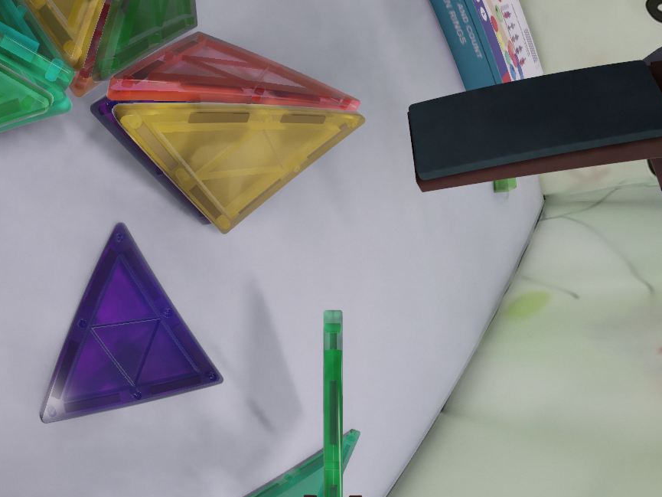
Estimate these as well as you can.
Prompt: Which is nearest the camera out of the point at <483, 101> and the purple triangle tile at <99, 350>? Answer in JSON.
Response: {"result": "point at <483, 101>"}

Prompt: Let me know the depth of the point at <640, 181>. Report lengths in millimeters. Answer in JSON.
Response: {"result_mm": 393}

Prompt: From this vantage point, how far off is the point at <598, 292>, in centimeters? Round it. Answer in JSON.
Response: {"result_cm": 31}

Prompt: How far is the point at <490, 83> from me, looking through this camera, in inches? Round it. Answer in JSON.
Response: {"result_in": 12}

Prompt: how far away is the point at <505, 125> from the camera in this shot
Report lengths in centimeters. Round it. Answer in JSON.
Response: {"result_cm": 8}

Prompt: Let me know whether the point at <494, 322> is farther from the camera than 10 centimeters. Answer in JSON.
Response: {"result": true}

